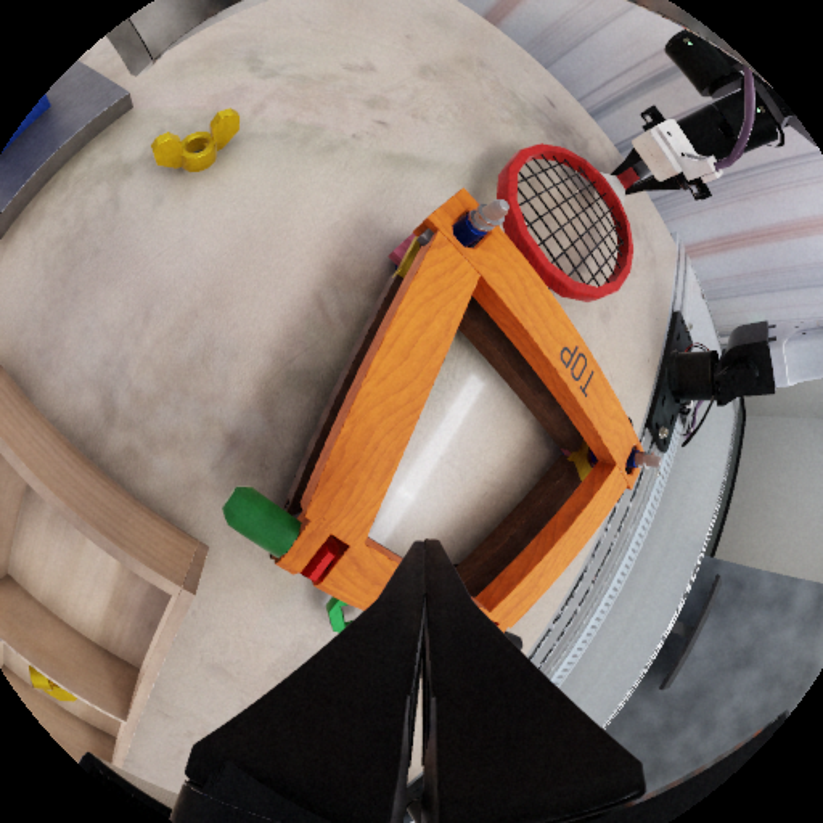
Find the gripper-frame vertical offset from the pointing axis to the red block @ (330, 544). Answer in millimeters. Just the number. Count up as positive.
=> -17
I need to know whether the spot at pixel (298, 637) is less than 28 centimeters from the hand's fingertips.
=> Yes
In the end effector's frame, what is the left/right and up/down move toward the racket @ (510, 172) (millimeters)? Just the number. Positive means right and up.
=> (53, 163)
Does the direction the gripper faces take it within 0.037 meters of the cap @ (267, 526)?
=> No
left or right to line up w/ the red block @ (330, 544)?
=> left
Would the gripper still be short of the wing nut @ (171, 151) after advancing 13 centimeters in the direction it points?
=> No
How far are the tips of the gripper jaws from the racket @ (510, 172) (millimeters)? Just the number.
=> 232
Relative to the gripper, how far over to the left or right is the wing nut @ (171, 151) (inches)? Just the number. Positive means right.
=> -5.3
